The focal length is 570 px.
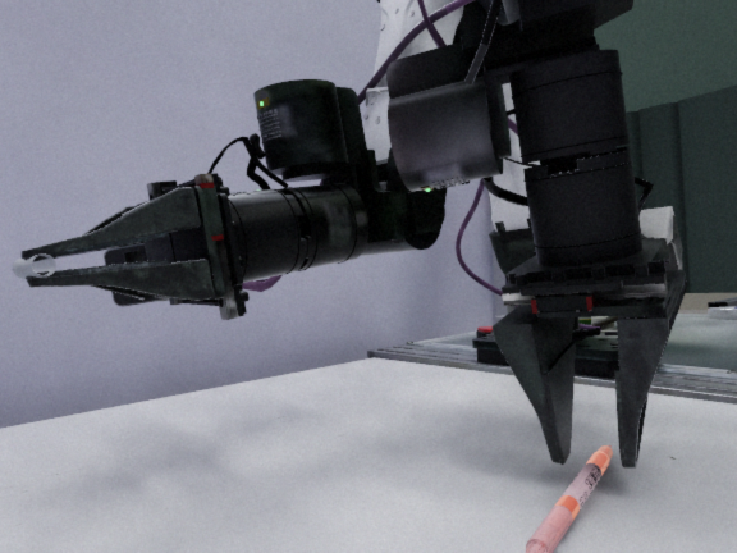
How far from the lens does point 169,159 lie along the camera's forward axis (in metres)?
0.715

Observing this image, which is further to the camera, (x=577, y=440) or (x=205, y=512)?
(x=577, y=440)

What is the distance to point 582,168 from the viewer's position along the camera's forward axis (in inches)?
10.99

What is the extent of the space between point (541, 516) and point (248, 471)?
189mm

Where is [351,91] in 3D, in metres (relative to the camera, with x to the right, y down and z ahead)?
(-0.012, -0.134, 0.414)

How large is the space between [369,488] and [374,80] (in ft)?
1.027

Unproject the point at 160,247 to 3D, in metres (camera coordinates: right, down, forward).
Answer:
(-0.128, -0.018, 0.362)

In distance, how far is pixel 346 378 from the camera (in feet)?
2.181

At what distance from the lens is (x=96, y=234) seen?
10.80 inches

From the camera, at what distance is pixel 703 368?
543mm

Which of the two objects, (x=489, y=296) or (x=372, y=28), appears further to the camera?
(x=489, y=296)

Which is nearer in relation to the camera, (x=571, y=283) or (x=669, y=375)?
(x=571, y=283)

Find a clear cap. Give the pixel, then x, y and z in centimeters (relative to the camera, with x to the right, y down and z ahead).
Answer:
(50, 265), at (-14.2, -0.5, 26.5)

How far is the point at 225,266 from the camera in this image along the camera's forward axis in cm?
31.9

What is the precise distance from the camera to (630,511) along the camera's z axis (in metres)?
0.262

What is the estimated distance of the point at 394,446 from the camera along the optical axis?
39.4 centimetres

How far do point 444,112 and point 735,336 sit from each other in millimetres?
631

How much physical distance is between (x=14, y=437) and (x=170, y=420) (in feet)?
0.421

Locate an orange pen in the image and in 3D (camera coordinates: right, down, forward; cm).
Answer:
(582, 484), at (10.6, 10.3, 27.4)
